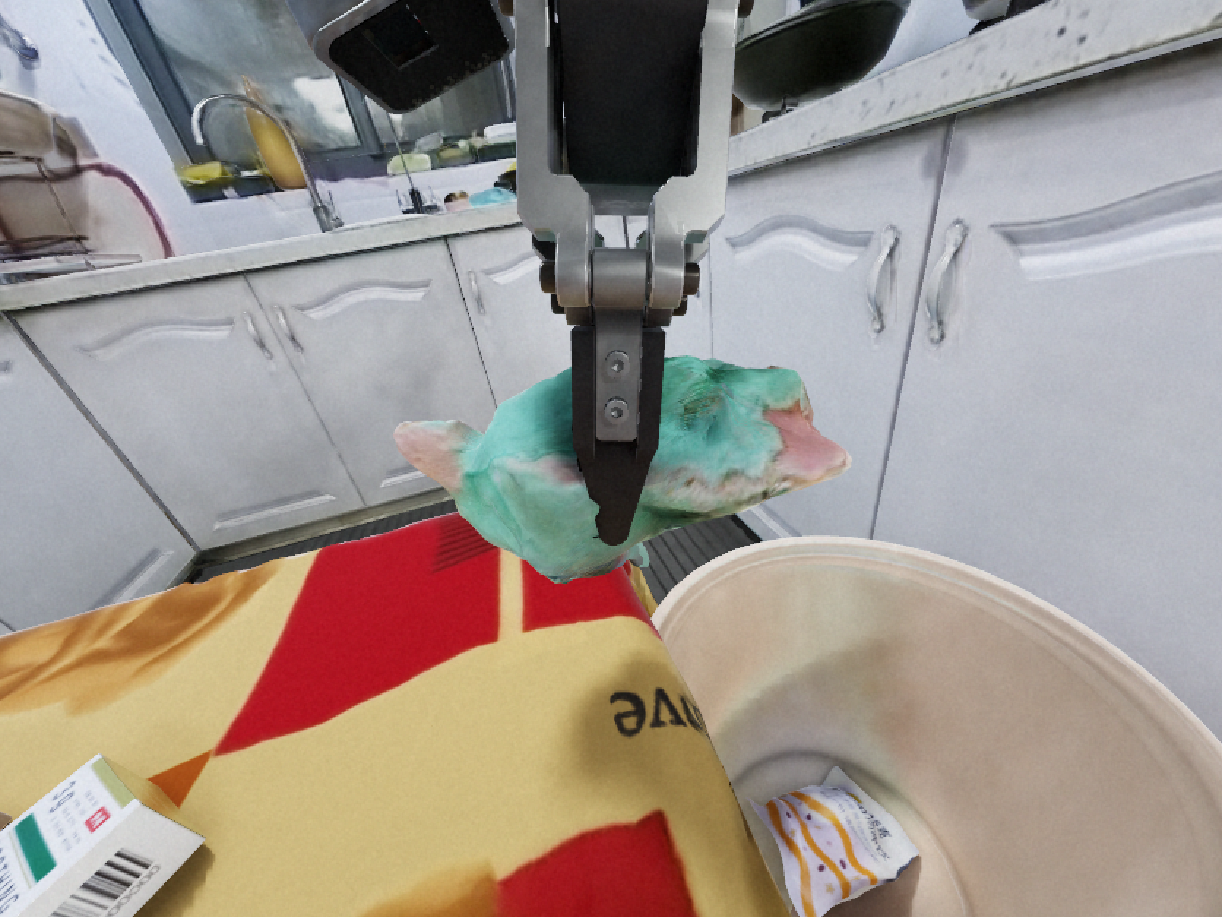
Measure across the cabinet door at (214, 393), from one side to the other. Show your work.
True span ≈ 48.1 cm
Edge pixels: (117, 445), (287, 356)
Apparent span = √((287 - 117)² + (445 - 356)²) = 192 px
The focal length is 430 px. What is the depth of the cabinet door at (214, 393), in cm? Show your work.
Distance = focal length · true span / apparent span = 430 · 48.1 / 192 = 107.7 cm
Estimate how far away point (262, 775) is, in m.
0.181
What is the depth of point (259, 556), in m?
1.313
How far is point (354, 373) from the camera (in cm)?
117.7
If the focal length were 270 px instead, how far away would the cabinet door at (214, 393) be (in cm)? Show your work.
Distance = focal length · true span / apparent span = 270 · 48.1 / 192 = 67.6 cm
